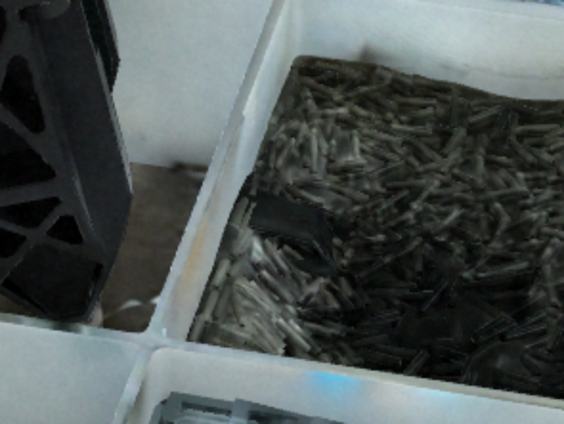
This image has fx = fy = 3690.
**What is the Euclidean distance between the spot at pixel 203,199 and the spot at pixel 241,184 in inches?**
Between the spot at pixel 203,199 and the spot at pixel 241,184, the distance is 0.7 inches.

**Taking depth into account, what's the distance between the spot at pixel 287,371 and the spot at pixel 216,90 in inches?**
Between the spot at pixel 287,371 and the spot at pixel 216,90, the distance is 3.5 inches.

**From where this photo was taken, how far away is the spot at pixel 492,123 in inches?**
The range from the camera to the spot at pixel 492,123 is 22.3 inches.

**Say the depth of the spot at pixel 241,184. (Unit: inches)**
The distance from the camera to the spot at pixel 241,184 is 21.6 inches.

